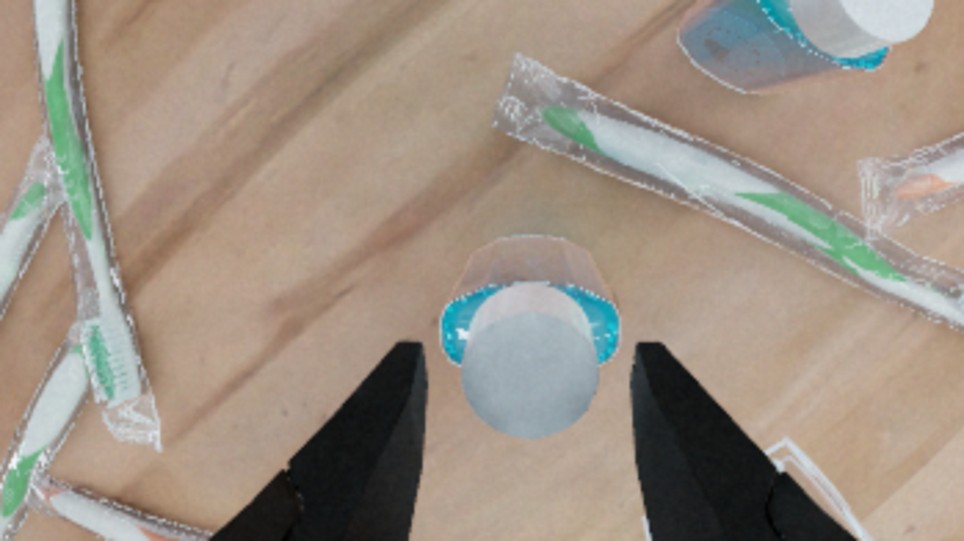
Q: The green toothbrush at <12, 506> - right of the hand or not?
1. Yes 2. No
A: 2. No
Q: Distance from the end of the fingers to the small white capped bottle at <769, 59>, please.
1. 196 mm 2. 88 mm 3. 131 mm
A: 2. 88 mm
Q: Fingertips to the orange toothbrush at <167, 539>: how far?
1. 351 mm 2. 97 mm 3. 184 mm 4. 51 mm
A: 3. 184 mm
Q: sideways move needed to align with the spot at pixel <352, 244>?
1. right by 54 mm 2. left by 54 mm
A: 2. left by 54 mm
Q: The gripper should point straight at the spot at pixel <937, 45>. How far must it move in each in-plane direction?
1. left by 138 mm, up by 34 mm 2. left by 138 mm, down by 34 mm 3. right by 138 mm, up by 34 mm 4. right by 138 mm, down by 34 mm
A: 3. right by 138 mm, up by 34 mm
